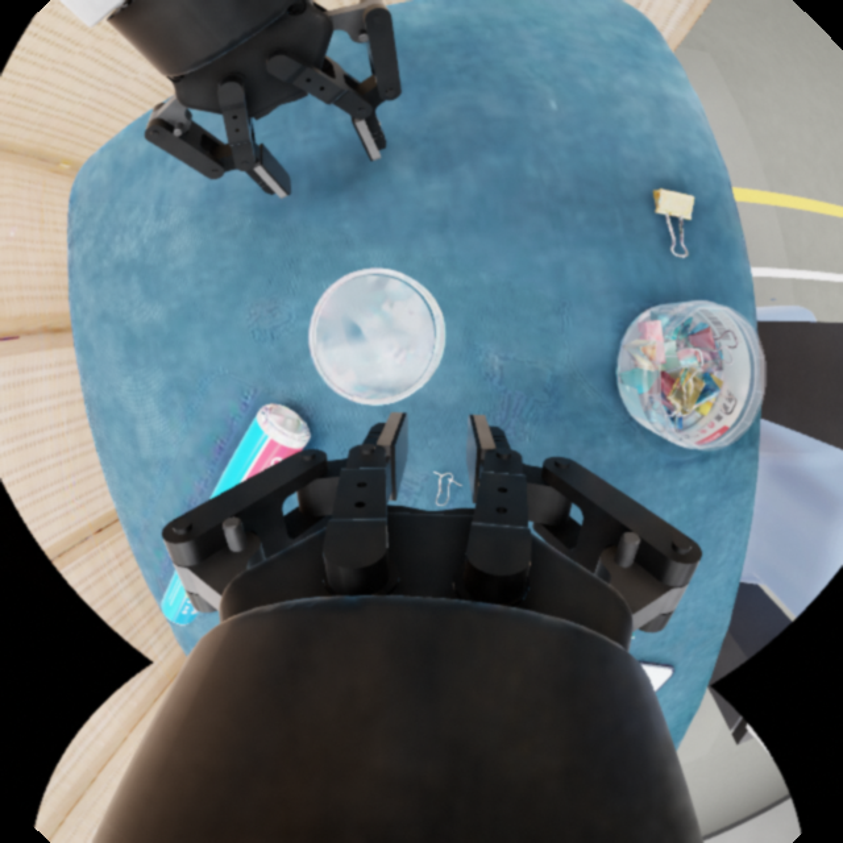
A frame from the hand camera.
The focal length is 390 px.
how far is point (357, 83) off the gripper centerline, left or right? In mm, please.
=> left by 46 millimetres
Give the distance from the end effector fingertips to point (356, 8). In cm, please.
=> around 20.7 centimetres
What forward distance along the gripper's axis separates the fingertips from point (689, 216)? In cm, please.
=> around 13.1 centimetres
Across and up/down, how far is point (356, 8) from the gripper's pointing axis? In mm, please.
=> left by 37 millimetres, up by 204 millimetres
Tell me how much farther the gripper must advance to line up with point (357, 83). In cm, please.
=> around 6.1 centimetres
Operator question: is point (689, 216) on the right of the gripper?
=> yes
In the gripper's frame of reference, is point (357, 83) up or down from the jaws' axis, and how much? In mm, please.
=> up by 185 millimetres
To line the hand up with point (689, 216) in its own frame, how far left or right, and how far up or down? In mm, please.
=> right by 198 millimetres, up by 136 millimetres
